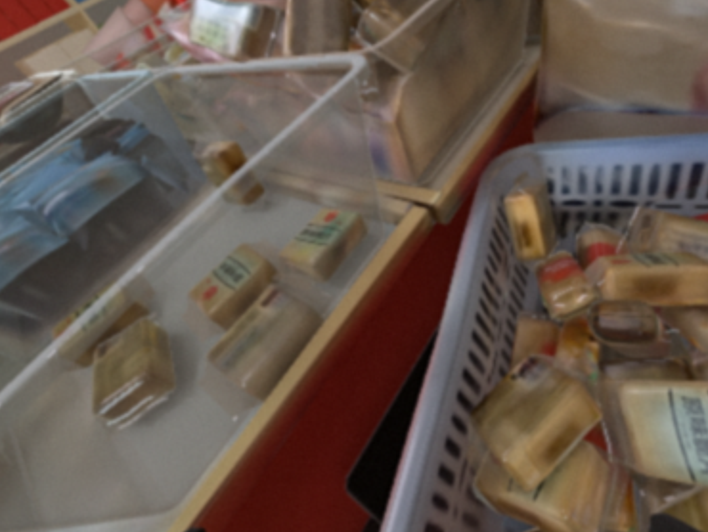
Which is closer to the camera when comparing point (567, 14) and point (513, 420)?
point (513, 420)

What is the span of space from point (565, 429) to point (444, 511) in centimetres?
8.8

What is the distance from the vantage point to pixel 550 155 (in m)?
0.325

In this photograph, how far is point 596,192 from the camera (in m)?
0.325

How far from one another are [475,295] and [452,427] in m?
0.094

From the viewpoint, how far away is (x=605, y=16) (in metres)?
0.272

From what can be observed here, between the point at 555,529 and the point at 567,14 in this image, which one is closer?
the point at 555,529

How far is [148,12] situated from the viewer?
3.560 ft

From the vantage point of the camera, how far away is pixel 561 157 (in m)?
0.321

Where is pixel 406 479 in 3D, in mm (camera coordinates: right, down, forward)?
(34, 117, 213)

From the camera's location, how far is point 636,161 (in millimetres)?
291

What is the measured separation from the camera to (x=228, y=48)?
0.999 ft

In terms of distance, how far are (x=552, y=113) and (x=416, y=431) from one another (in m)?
0.352

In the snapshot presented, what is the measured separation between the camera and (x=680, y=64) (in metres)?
0.257

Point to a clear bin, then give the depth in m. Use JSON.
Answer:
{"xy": [439, 88], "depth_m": 0.287}

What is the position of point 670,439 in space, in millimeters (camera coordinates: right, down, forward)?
(173, 91, 186)

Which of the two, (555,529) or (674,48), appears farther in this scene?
(674,48)

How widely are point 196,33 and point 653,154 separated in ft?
1.350
